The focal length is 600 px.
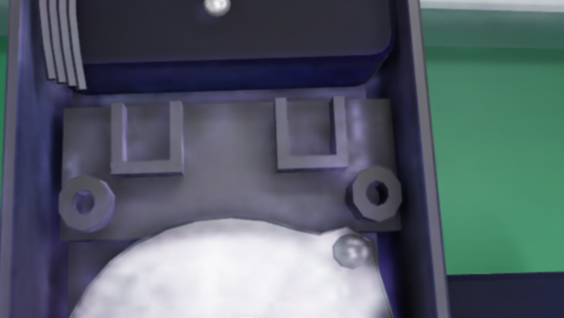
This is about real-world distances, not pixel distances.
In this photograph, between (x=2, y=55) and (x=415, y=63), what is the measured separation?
0.239 meters

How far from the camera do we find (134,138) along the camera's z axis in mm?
94

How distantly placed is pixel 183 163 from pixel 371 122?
31mm

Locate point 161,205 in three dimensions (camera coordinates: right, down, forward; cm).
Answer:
(-1.9, 0.7, 9.3)

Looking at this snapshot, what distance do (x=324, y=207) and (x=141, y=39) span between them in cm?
3.9

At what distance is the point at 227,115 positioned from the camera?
0.316 feet

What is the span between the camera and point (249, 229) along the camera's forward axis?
0.295ft

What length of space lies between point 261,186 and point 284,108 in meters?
0.013

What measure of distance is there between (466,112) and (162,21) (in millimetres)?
219

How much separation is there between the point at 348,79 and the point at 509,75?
0.722 ft

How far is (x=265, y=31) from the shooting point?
91mm

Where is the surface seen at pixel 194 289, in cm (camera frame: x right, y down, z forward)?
(-1.3, 1.9, 8.8)

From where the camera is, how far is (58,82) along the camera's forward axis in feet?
0.284

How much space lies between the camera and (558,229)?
26.0 cm

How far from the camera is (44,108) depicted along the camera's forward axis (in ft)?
0.306

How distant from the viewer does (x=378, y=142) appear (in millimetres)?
98

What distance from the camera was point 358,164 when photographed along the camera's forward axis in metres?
0.097

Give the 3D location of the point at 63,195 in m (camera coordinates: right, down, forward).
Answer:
(-0.033, 0.005, 0.087)
